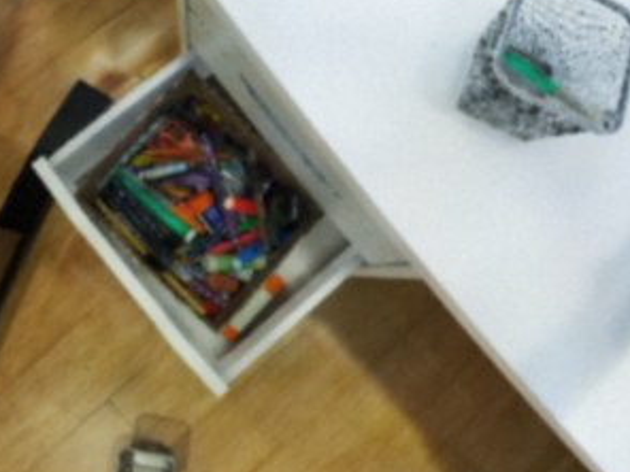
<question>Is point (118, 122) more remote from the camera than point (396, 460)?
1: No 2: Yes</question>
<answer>1</answer>
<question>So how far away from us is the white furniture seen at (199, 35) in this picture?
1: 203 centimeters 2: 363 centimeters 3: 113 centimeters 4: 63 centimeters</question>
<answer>4</answer>
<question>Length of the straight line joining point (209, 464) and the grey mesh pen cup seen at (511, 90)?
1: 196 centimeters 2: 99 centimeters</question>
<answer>2</answer>
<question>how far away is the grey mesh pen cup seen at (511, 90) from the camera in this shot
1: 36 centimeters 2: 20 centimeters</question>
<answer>1</answer>
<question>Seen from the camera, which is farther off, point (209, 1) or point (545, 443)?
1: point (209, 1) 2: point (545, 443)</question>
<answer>2</answer>
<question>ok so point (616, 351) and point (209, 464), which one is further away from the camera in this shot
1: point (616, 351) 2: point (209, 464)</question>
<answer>2</answer>
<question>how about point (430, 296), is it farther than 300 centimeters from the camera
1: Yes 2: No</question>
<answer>2</answer>
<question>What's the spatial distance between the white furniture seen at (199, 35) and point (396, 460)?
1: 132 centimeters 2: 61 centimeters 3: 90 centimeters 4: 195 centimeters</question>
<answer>3</answer>
